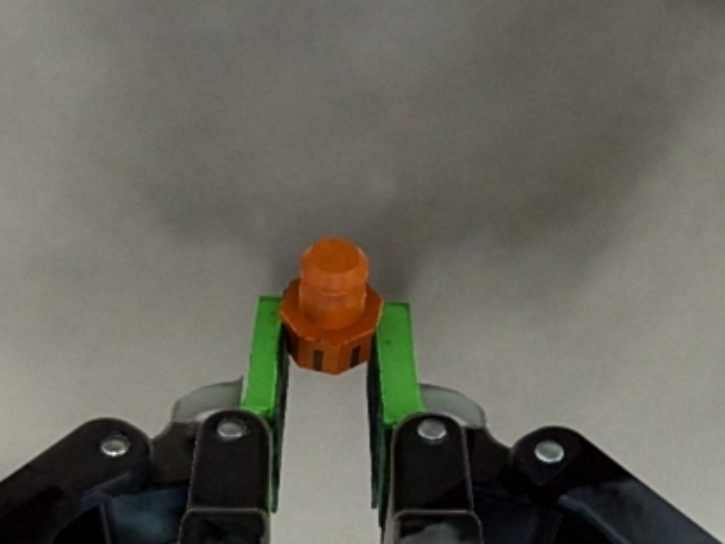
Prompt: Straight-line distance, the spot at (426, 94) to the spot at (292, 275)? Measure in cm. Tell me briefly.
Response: Close to 5.8 centimetres.

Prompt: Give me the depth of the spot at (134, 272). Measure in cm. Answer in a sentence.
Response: Its depth is about 17.7 centimetres.

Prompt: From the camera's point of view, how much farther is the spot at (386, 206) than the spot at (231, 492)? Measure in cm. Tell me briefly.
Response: Something like 5.7 centimetres.

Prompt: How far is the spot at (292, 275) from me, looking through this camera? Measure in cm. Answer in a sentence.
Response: It's 17.8 centimetres away.

